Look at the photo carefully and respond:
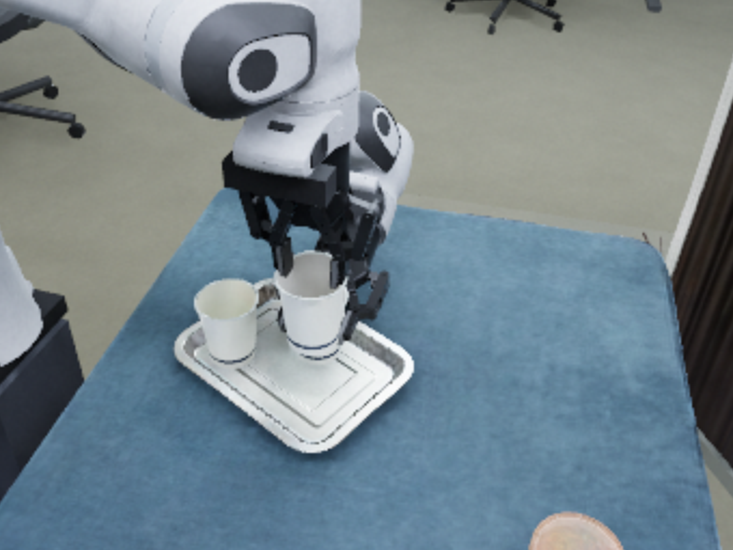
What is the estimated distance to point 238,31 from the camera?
1.633 feet

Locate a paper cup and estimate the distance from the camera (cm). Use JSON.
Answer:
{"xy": [320, 320], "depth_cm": 76.5}

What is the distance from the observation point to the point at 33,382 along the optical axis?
94.9 centimetres

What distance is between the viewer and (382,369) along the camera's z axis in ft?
3.044

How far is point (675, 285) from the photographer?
4.901 ft

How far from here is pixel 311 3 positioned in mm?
541

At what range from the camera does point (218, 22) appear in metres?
0.495

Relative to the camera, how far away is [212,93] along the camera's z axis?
51.4 cm

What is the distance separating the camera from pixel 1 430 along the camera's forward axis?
92.0 centimetres
